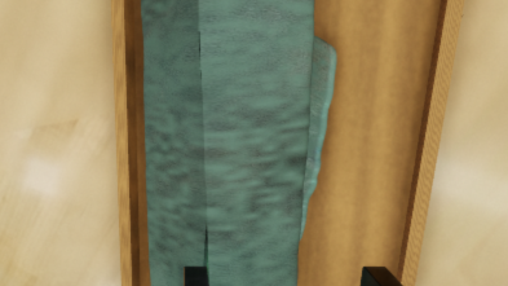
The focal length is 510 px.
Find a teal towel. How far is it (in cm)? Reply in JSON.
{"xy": [221, 40], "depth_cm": 24.9}
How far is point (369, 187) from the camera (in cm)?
31.1
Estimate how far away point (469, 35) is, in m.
0.281
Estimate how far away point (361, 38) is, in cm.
28.6
